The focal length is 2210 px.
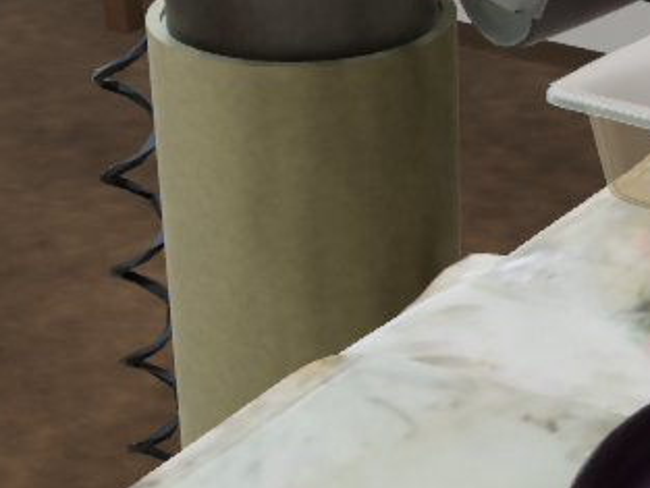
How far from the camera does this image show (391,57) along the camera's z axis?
1080 millimetres

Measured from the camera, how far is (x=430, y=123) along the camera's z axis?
1114mm

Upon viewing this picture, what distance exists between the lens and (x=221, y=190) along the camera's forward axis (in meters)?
1.111

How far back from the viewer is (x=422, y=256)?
1.138 m

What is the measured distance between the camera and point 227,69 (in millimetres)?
1079

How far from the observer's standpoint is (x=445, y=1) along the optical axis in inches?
45.25

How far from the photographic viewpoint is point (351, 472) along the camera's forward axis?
1.819 ft
